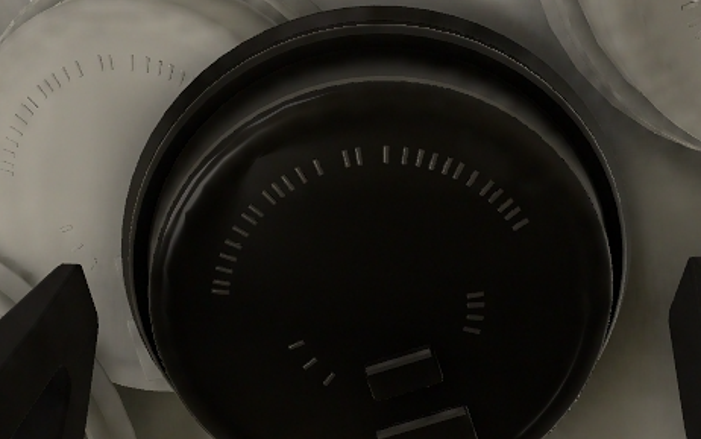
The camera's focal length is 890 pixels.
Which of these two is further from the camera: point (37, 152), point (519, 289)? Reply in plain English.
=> Point (37, 152) sits farther back.
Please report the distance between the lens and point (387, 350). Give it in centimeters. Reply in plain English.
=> That's 13.5 cm.
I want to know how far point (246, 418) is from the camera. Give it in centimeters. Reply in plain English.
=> 13.8 cm from the camera.
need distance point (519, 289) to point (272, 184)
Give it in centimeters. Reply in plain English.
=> It comes to 4.0 cm.
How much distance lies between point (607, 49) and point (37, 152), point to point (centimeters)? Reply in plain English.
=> ~9.4 cm
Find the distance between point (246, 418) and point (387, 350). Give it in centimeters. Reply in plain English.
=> Roughly 2.5 cm in a straight line.
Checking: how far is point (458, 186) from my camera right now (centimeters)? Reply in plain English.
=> Estimated at 12.6 cm.
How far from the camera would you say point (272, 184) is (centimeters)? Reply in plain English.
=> Somewhere near 12.5 cm.
